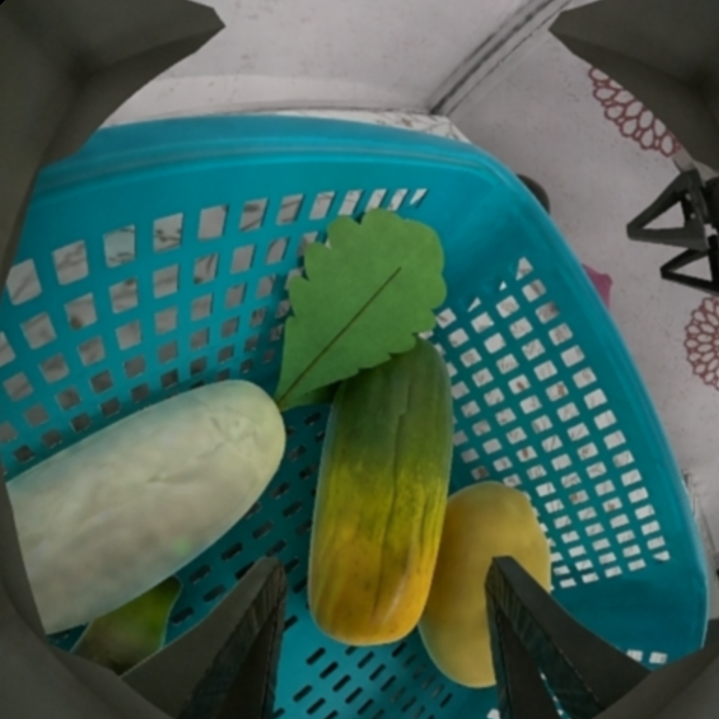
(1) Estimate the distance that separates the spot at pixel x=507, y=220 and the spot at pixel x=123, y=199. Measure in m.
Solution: 0.135 m
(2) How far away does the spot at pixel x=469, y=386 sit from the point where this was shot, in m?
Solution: 0.169 m
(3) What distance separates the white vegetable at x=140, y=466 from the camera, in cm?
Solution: 7.8 cm
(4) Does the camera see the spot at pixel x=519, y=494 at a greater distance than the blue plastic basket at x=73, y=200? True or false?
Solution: True
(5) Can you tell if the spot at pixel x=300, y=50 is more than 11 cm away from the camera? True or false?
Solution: True
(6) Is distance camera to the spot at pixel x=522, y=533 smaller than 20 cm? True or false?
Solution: True
